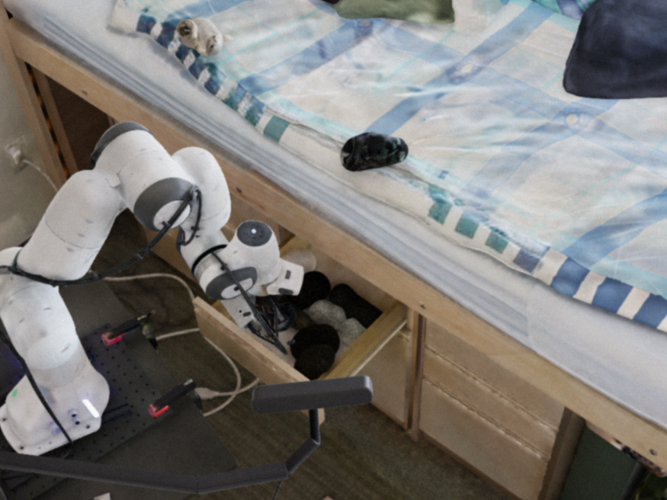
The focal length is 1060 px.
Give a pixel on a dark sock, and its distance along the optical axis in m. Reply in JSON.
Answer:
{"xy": [358, 154], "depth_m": 2.028}

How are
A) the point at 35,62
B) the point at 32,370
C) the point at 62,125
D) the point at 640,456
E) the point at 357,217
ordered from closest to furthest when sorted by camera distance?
the point at 32,370, the point at 357,217, the point at 640,456, the point at 35,62, the point at 62,125

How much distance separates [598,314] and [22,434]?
3.688ft

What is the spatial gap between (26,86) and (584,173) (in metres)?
1.54

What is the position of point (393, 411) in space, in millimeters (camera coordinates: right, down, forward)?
(164, 442, 2877)

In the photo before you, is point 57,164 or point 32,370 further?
point 57,164

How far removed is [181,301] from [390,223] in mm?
1332

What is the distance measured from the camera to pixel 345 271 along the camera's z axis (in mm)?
2608

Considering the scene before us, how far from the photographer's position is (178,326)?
3.18 metres

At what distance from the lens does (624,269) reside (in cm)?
187.8

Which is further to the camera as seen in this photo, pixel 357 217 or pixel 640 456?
pixel 640 456

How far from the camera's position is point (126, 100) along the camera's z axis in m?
2.46

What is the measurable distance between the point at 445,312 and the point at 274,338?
34.9cm

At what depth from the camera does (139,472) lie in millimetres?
1570

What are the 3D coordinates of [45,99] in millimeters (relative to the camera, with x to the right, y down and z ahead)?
(-782, -409, 2881)

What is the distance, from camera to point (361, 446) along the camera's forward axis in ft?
9.60

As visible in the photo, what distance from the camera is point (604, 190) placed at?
198.9cm

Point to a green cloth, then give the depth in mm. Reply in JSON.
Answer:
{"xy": [434, 5], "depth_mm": 2314}

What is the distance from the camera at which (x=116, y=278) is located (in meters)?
3.28
